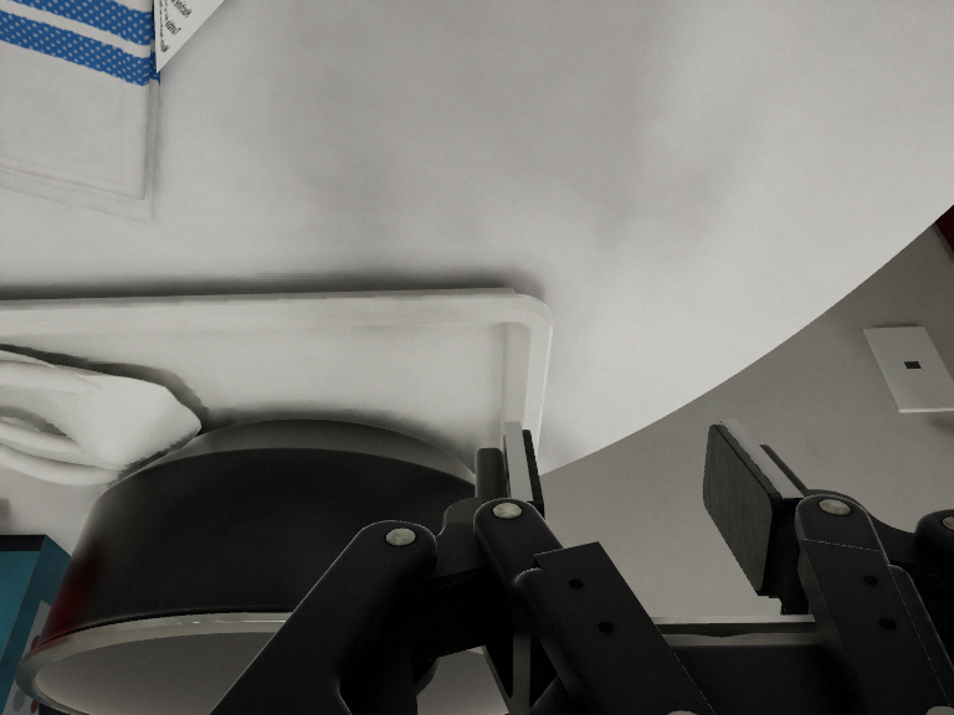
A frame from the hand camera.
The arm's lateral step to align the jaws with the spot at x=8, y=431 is 24.4 centimetres left.
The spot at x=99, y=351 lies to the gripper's left.
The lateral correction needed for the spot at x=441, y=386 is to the left.
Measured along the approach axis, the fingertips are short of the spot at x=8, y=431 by 13.7 centimetres.
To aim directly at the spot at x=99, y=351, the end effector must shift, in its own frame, down.
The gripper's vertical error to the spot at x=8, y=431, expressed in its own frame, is 5.5 centimetres down.
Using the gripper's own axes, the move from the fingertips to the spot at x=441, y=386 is 5.0 centimetres left, 4.4 centimetres down and 16.3 centimetres forward.
